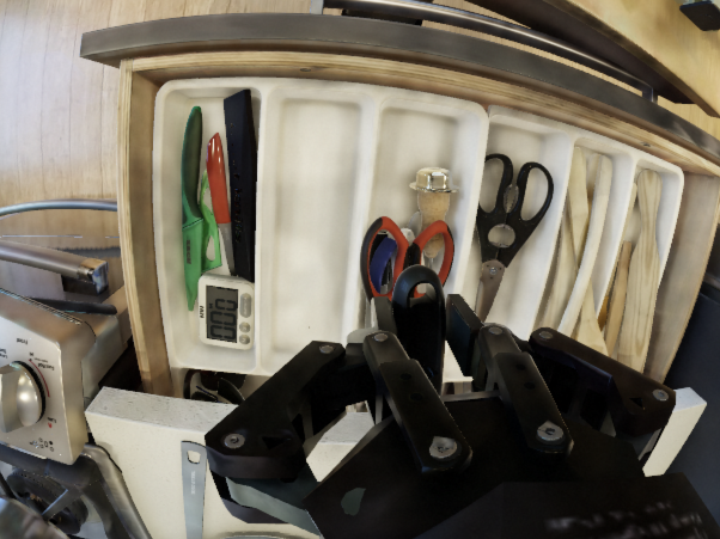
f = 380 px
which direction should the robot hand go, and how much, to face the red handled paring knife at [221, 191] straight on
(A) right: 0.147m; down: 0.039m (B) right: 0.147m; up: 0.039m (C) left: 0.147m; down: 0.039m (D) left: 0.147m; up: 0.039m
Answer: (D) left: 0.147m; up: 0.039m
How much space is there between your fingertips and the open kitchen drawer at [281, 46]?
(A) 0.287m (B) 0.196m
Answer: (B) 0.196m
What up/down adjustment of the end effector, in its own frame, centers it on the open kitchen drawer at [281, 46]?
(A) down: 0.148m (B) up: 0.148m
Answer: (B) up: 0.148m
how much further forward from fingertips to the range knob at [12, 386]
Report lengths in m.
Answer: 0.008m
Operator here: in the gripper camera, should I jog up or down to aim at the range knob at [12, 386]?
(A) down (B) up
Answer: (A) down
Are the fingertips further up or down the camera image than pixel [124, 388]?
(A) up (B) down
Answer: (A) up
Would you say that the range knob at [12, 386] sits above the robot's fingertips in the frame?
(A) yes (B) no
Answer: (B) no
